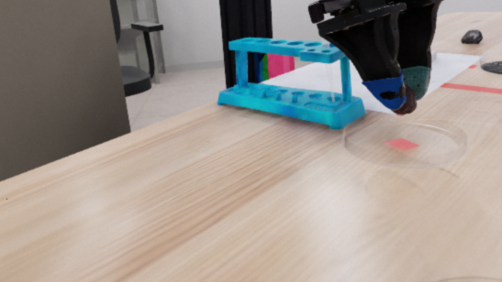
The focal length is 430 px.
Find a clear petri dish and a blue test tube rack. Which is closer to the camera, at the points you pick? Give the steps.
Clear petri dish: pixel (408, 140), depth ~ 37.2 cm
Blue test tube rack: pixel (260, 99), depth ~ 47.7 cm
Compare the depths: 37.2 < 47.7
Answer: clear petri dish
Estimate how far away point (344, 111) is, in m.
0.420
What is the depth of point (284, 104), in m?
0.453
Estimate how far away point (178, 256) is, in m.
0.252
